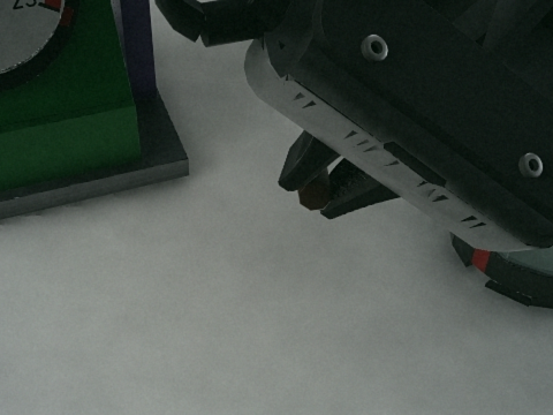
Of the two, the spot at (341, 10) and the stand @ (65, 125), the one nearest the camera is the spot at (341, 10).
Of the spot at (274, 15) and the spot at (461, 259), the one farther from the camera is the spot at (461, 259).
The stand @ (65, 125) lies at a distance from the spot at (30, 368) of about 110mm.
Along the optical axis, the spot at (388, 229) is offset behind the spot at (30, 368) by 59mm.
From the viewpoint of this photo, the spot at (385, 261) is 429mm away.
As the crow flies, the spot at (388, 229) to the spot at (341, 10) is 260mm.
